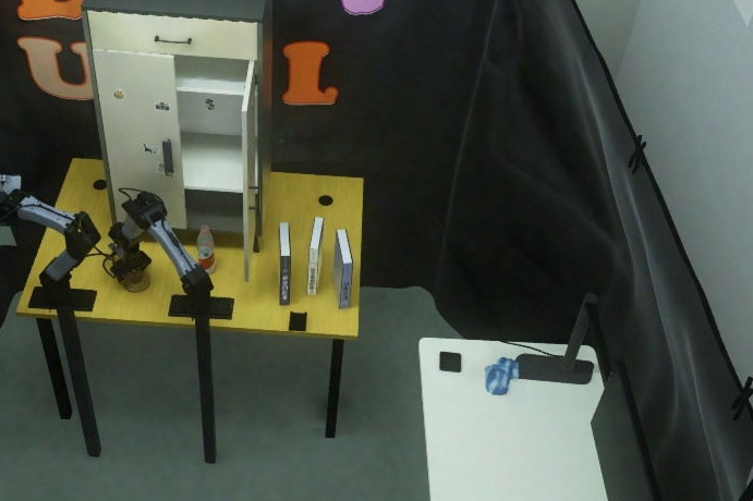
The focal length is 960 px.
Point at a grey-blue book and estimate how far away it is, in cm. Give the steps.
Pixel: (344, 282)
Endpoints: (339, 309), (346, 228)
Apparent span = √((346 - 339)² + (309 - 228)²) = 81 px
True span ≈ 29.5 cm
Depth = focal length × true span / apparent span = 960 × 29.5 / 81 = 349.6 cm
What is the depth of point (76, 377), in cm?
345.3
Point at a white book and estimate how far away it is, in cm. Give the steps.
Pixel: (314, 255)
Endpoints: (312, 294), (317, 218)
Apparent span = √((317 - 312)² + (294 - 218)²) = 76 px
True span ≈ 29.1 cm
Depth = focal length × true span / apparent span = 960 × 29.1 / 76 = 367.6 cm
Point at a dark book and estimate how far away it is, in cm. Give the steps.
Pixel: (287, 263)
Endpoints: (284, 223), (284, 304)
Apparent span = 304 - 223 = 81 px
True span ≈ 30.5 cm
Depth = focal length × true span / apparent span = 960 × 30.5 / 81 = 361.5 cm
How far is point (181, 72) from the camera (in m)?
3.21
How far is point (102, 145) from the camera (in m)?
3.31
